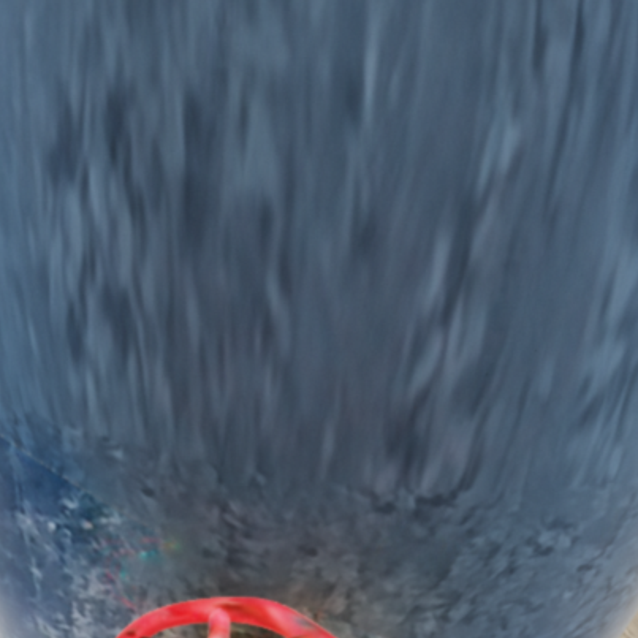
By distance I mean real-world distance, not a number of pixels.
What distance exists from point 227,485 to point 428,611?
0.09 m

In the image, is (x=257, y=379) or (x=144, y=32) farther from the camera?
(x=257, y=379)

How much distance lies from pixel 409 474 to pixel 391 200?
0.273ft

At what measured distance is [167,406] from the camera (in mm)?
185

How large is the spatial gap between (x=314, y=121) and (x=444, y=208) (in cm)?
3.9

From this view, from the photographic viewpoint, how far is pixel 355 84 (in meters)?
0.15

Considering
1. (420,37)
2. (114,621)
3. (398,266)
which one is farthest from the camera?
(114,621)

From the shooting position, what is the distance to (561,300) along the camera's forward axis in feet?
0.56

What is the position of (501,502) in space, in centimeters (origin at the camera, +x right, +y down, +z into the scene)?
(6.2, 5.8, 19.5)

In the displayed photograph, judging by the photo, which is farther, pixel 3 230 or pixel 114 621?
pixel 114 621

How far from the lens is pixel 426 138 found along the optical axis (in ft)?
0.49

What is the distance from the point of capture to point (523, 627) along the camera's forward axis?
9.05 inches

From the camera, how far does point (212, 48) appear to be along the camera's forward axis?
0.15m

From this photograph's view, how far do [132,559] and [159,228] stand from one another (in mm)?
128

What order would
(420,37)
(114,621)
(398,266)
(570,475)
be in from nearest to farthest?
(420,37) < (398,266) < (570,475) < (114,621)

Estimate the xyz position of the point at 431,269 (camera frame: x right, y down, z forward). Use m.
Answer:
(0.030, -0.013, 0.163)

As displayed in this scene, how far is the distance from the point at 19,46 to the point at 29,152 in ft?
0.11

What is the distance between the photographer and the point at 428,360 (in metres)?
0.17

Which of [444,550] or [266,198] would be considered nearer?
[266,198]

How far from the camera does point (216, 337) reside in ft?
0.57

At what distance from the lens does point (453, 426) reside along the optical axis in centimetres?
18.1

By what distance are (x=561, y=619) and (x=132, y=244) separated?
0.754 feet

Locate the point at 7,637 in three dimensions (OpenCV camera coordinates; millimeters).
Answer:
(-180, 182, 296)
